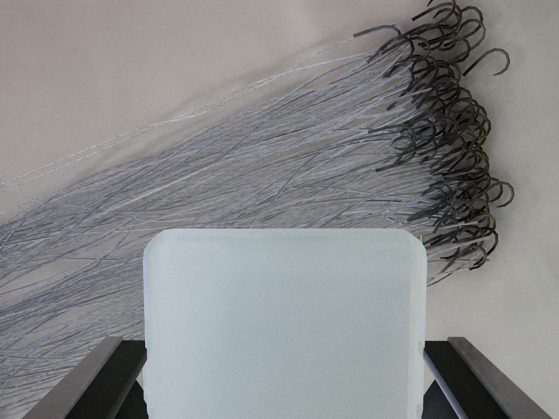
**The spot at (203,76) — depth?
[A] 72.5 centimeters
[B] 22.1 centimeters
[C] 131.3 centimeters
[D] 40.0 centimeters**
B

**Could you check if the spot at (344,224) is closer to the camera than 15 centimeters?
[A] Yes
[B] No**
B

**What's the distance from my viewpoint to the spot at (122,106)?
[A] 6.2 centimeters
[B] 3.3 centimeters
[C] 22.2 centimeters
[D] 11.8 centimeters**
C

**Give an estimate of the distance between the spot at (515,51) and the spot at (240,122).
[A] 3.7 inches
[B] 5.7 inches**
A

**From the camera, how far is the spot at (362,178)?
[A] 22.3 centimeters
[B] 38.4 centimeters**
A

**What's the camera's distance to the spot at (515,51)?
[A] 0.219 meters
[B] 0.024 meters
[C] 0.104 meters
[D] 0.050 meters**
A

